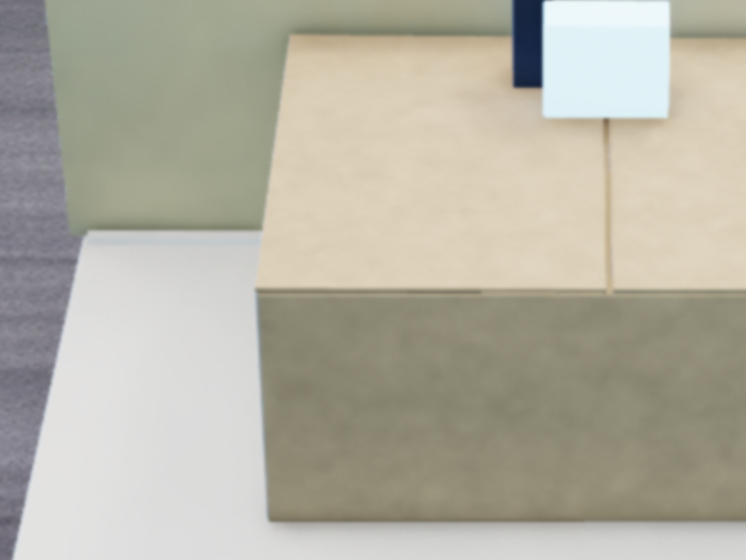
Q: Can the hand, opened 0.1ft, get around the pale blue box located at (x=611, y=63)?
a) No
b) Yes
A: a)
Q: Tell me the distance from the viewpoint to the pale blue box located at (x=611, y=63).
a) 12ft
b) 9ft
c) 6ft
A: b)
Q: Can you tell how far the cardboard box located at (x=413, y=168) is from the camera?
a) 4ft
b) 9ft
A: b)
